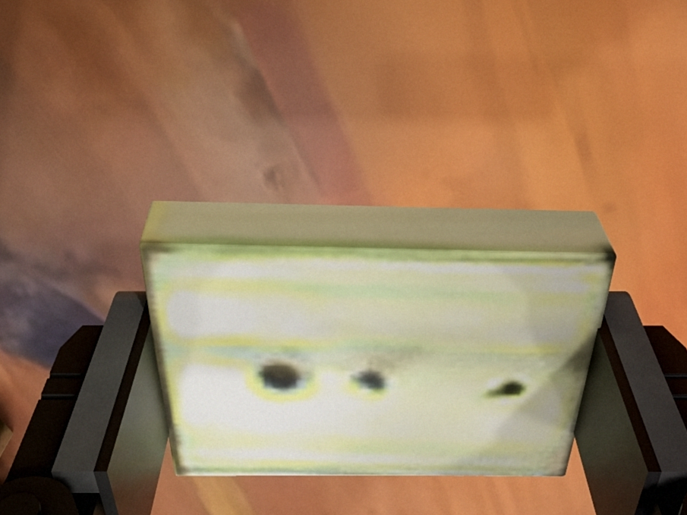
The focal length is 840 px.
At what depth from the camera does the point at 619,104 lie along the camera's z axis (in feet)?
0.607

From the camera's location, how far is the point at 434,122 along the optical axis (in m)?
0.188

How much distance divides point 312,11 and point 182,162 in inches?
1.86

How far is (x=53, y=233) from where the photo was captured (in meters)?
0.208

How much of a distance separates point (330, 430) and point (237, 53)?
0.087 meters

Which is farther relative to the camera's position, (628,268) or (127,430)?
(628,268)

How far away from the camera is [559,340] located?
121mm

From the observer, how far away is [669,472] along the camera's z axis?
0.325 feet

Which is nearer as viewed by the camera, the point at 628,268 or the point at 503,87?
the point at 503,87

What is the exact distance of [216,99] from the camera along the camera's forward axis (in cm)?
18.6

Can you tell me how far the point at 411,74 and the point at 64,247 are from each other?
9.6 centimetres

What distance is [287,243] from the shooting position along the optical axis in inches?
4.43

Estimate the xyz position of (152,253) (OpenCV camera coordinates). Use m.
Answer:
(-0.026, -0.001, 0.113)

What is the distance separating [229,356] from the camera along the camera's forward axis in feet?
0.406

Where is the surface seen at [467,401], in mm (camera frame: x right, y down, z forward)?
(19, 22, 129)

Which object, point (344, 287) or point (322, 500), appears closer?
point (344, 287)

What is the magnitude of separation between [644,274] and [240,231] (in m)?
0.133
